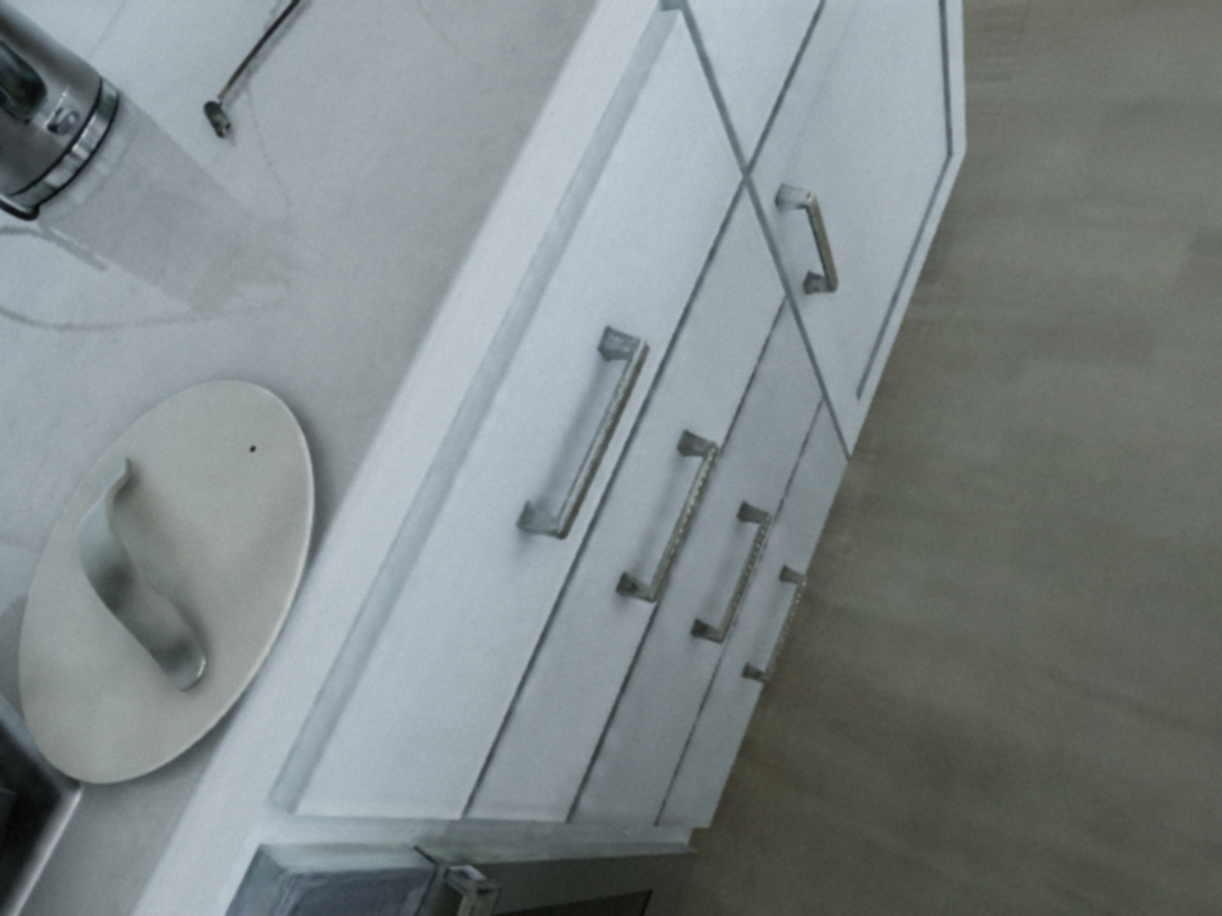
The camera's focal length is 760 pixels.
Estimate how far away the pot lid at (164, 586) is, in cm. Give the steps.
Physical size ≈ 19.8 cm
Endpoints: (70, 776), (264, 389)
Apparent size = √((264 − 70)² + (776 − 389)²) = 433 px
Depth = focal length × physical size / apparent size = 760 × 19.8 / 433 = 34.8 cm
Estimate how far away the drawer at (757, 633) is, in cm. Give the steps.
Physical size ≈ 52.4 cm
Endpoints: (683, 825), (836, 433)
Apparent size = √((836 − 683)² + (825 − 433)²) = 421 px
Depth = focal length × physical size / apparent size = 760 × 52.4 / 421 = 94.6 cm
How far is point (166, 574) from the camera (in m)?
0.365
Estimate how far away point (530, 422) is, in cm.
46.7
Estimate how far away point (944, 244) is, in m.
1.260
